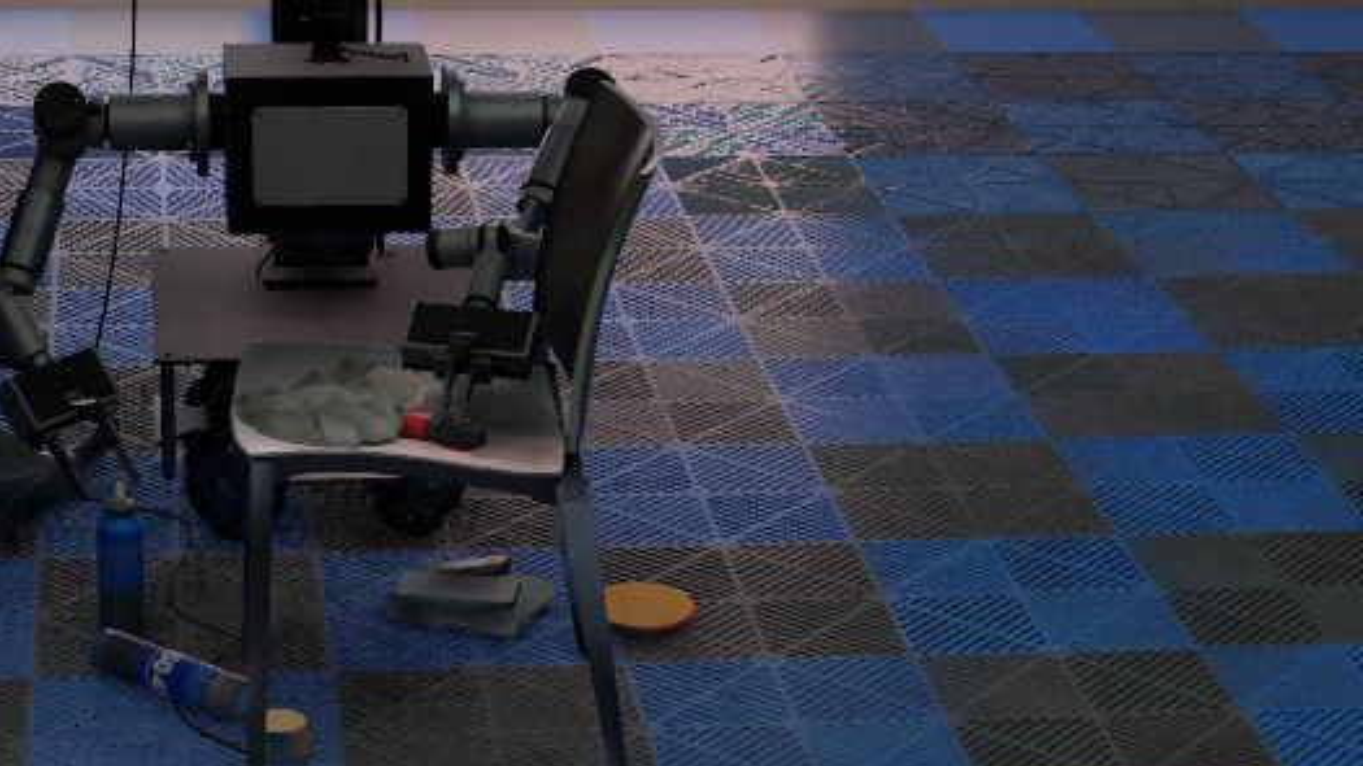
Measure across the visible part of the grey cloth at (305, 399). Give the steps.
Physical size ≈ 24.7 cm
Opposite edges: (234, 399), (430, 399)
Size in pixels = 430 − 234 = 196 px
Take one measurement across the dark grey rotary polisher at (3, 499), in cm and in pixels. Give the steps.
Physical size ≈ 15.7 cm
Opposite edges: (3, 431), (3, 539)
Size in pixels = 539 − 431 = 108 px
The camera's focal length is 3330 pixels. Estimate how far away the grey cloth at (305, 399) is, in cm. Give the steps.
Distance from the camera = focal length × physical size ÷ size in pixels = 3330 × 24.7 ÷ 196 = 419.6 cm
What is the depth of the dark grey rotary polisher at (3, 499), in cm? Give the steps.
Distance from the camera = focal length × physical size ÷ size in pixels = 3330 × 15.7 ÷ 108 = 484.1 cm
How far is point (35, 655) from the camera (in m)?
4.49
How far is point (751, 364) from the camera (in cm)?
563.9
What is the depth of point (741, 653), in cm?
455.4
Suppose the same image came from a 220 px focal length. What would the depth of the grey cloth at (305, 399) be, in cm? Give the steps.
Distance from the camera = focal length × physical size ÷ size in pixels = 220 × 24.7 ÷ 196 = 27.7 cm
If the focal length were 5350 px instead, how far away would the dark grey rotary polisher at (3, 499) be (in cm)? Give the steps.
Distance from the camera = focal length × physical size ÷ size in pixels = 5350 × 15.7 ÷ 108 = 777.7 cm
